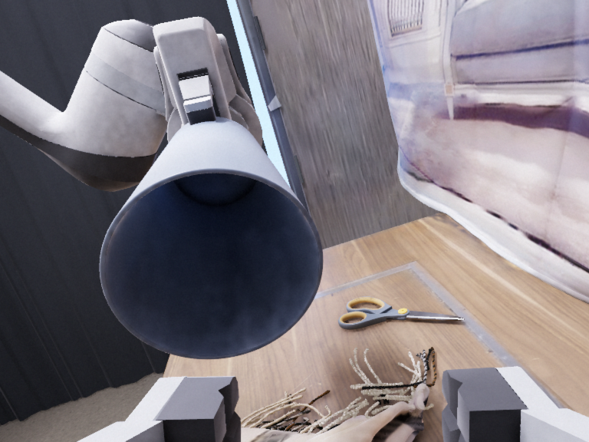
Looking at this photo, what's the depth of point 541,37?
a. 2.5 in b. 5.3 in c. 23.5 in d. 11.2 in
c
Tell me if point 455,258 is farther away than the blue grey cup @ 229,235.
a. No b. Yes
b
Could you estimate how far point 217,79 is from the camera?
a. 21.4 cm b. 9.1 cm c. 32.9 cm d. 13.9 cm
c
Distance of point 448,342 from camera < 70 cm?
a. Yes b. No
a
